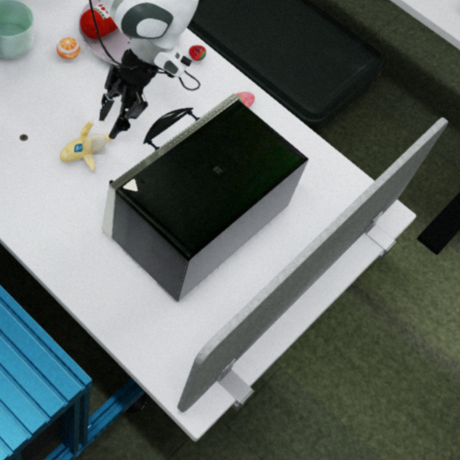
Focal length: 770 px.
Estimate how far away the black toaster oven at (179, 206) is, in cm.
163.3
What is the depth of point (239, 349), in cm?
150.1
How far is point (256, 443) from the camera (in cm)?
208.7
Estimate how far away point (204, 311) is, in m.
1.64
